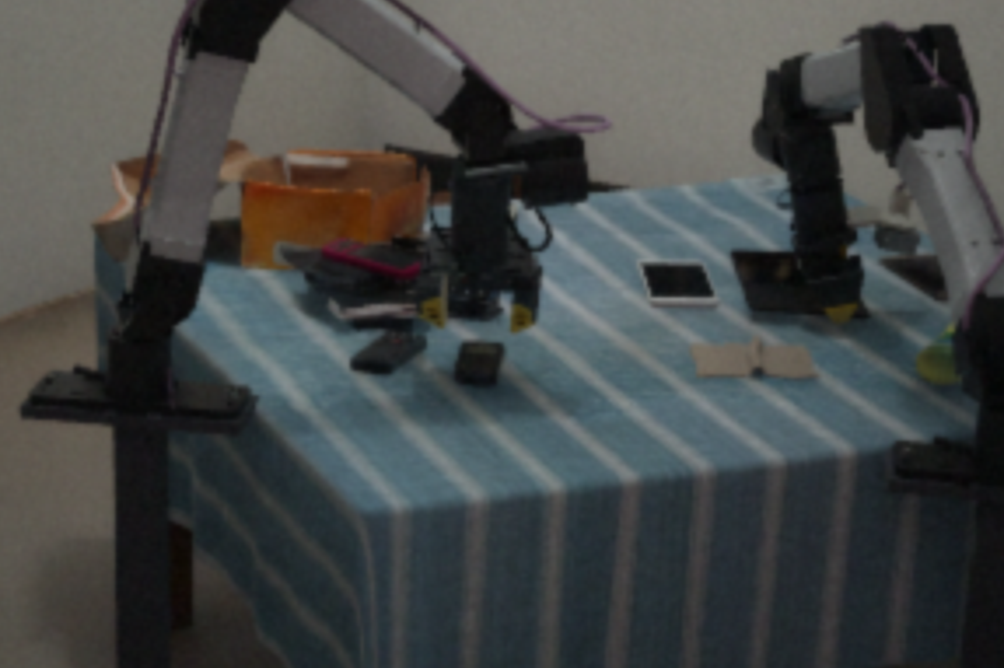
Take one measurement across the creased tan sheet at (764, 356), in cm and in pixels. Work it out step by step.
Real span ~ 12.1 cm
Endpoints: (693, 356), (811, 356)
Span in the image = 811 - 693 = 118 px
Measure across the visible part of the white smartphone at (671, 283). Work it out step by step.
Real span ~ 7.7 cm
Endpoints: (640, 283), (709, 283)
Span in the image = 709 - 640 = 69 px
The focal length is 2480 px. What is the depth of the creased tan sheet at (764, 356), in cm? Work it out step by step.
Distance from the camera = focal length * real span / span in the image = 2480 * 12.1 / 118 = 254.3 cm
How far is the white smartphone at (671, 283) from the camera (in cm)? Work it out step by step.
Distance from the camera = focal length * real span / span in the image = 2480 * 7.7 / 69 = 276.8 cm
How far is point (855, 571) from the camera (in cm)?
233.2
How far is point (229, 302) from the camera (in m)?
2.626
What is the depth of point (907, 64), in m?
2.384
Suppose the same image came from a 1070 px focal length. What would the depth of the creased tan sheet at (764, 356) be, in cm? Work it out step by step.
Distance from the camera = focal length * real span / span in the image = 1070 * 12.1 / 118 = 109.7 cm
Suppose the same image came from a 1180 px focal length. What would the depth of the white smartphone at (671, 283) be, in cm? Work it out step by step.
Distance from the camera = focal length * real span / span in the image = 1180 * 7.7 / 69 = 131.7 cm
